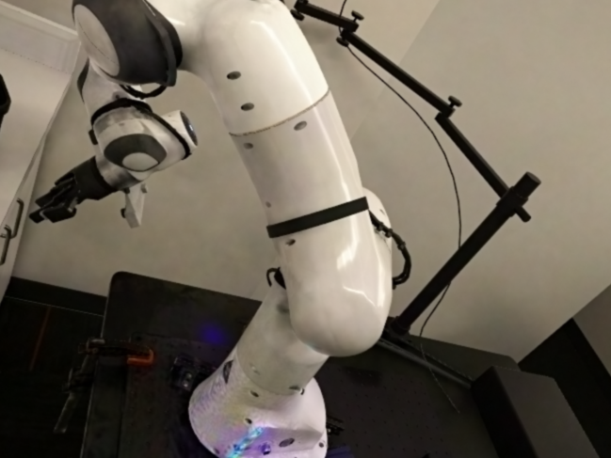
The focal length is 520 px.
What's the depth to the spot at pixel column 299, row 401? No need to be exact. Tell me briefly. Approximately 71 cm.
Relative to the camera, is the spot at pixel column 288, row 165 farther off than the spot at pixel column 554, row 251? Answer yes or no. no
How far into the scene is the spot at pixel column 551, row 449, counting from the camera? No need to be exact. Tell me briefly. Approximately 102 cm.
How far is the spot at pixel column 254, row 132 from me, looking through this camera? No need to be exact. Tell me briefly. 49 cm, roughly.
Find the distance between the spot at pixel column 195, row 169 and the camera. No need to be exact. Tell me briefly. Roughly 149 cm from the viewpoint.
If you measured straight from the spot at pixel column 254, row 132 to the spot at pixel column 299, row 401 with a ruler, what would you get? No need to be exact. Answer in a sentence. I'd say 40 cm.
